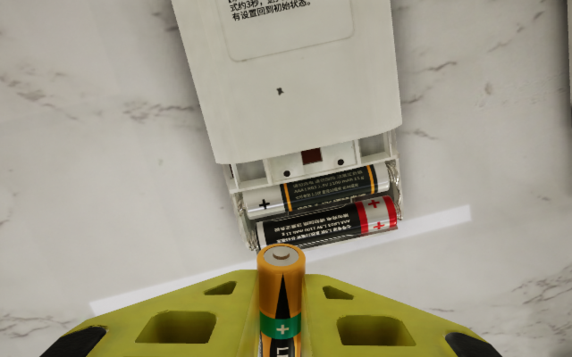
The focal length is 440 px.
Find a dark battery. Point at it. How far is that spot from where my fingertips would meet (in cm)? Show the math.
Where the fingertips would meet: at (281, 280), depth ≈ 9.9 cm
Dark battery: at (308, 231), depth ≈ 13.2 cm
Forward = object depth − fingertip depth = 13.2 − 9.9 = 3.3 cm
Right of the fingertips ≈ 0.8 cm
Down from the fingertips ≈ -0.7 cm
Distance = √(forward² + right² + down²) = √(3.3² + 0.8² + (-0.7)²) = 3.5 cm
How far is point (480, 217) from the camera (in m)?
0.152
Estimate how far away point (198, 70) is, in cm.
11.2
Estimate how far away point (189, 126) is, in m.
0.134
